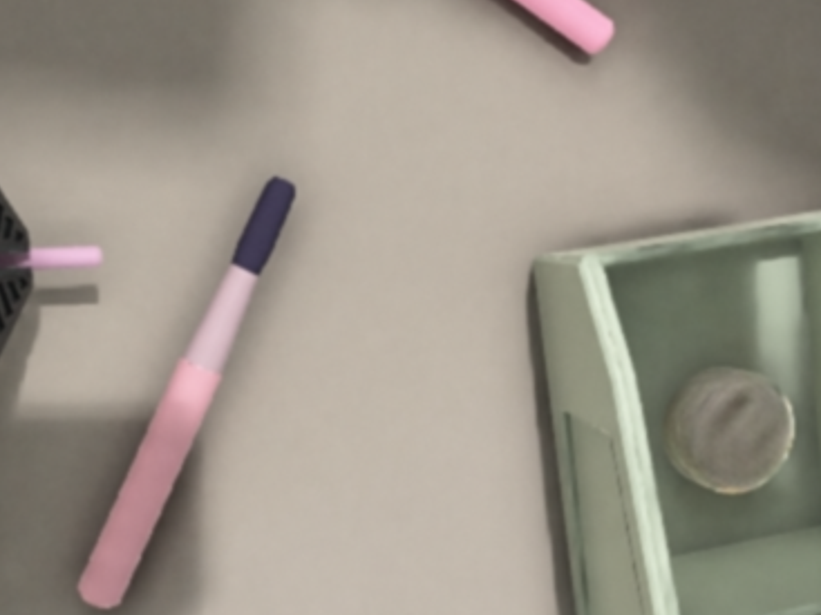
| the thick pink brush at (124, 517) length estimate (centimeters) | 11.0 |
| the thick pink brush at (124, 517) physical width (centimeters) | 1.1 |
| the small round cap width estimate (centimeters) | 3.3 |
| the thick pink brush at (124, 517) z distance from camera (centimeters) | 23.7 |
